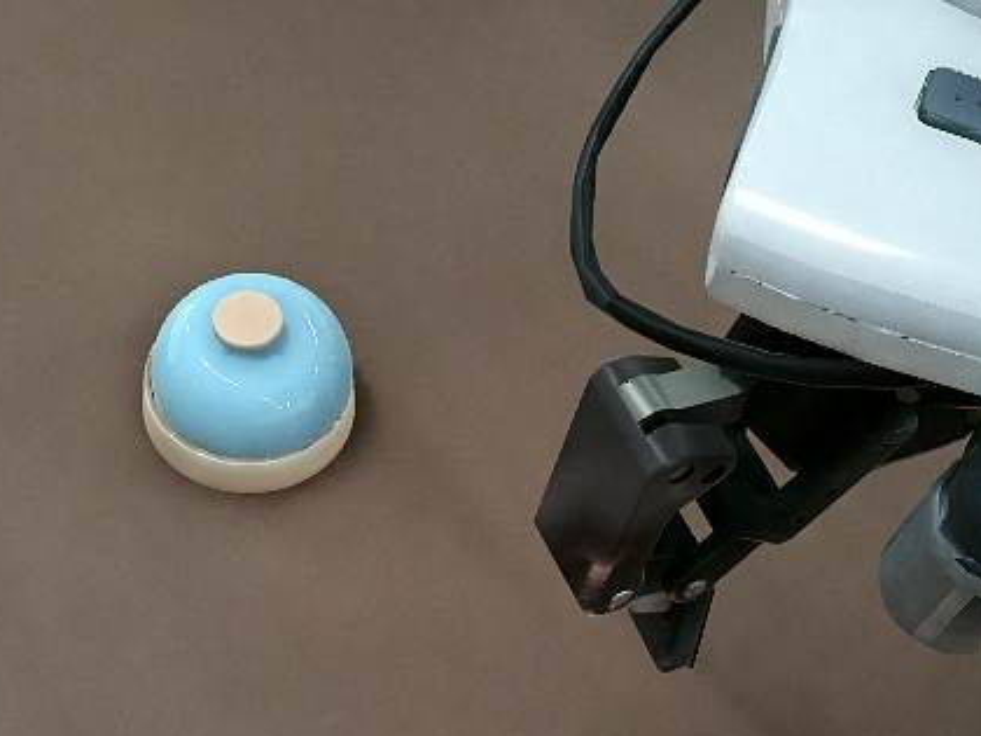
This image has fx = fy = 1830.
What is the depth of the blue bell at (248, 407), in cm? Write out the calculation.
Physical span ≈ 6.5 cm
Endpoints: (248, 273), (248, 493)
Span in the image = 493 - 273 = 220 px
Depth = focal length × physical span / span in the image = 1830 × 6.5 / 220 = 54.1 cm
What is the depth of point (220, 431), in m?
0.53
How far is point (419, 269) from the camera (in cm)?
59.8
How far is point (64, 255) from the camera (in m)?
0.59
